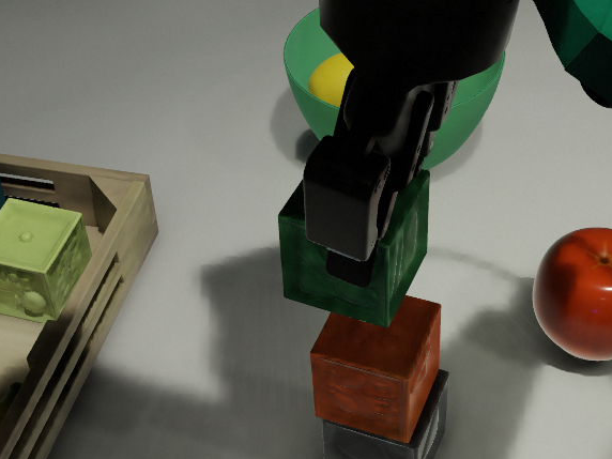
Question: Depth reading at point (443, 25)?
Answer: 41 cm

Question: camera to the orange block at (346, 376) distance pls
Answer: 60 cm

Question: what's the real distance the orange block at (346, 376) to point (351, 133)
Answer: 19 cm

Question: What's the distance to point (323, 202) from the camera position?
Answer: 45 cm

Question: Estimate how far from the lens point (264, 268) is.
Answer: 79 cm

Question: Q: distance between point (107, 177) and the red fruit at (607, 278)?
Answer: 33 cm

